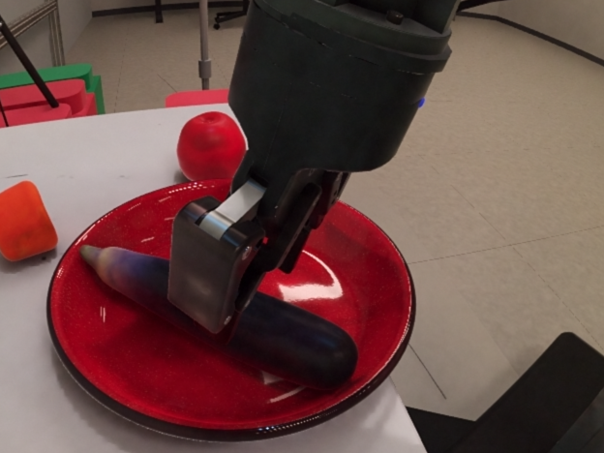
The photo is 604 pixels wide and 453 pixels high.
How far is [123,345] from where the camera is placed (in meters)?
0.285

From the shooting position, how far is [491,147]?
1968mm

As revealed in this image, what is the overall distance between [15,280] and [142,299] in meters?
0.126

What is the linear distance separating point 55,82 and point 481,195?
4.589 feet

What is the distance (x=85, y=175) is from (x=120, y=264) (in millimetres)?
221

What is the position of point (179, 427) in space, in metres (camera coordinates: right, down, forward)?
(-0.057, 0.098, 0.206)

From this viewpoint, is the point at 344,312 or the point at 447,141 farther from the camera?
the point at 447,141

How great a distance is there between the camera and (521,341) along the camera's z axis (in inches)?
40.83

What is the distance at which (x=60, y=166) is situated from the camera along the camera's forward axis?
485 millimetres

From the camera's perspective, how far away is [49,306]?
0.258 metres

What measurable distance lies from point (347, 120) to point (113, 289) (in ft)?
0.809

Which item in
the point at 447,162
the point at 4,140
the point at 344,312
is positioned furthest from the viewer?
the point at 447,162

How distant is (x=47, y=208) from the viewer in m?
0.413

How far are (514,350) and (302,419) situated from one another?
96.3cm

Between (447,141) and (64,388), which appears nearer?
(64,388)

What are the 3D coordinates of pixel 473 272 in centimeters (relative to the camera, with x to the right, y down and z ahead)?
(48.1, 12.7, 124.3)

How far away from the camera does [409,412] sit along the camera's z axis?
744 mm

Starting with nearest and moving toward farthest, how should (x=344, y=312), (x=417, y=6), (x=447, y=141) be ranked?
(x=417, y=6)
(x=344, y=312)
(x=447, y=141)

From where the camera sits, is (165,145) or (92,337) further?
(165,145)

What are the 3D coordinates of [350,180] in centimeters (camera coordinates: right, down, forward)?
(17.0, -15.9, 161.2)

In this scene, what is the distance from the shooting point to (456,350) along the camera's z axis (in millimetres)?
1007

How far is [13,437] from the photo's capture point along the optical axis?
0.713 ft

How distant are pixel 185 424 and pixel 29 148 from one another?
1.540ft
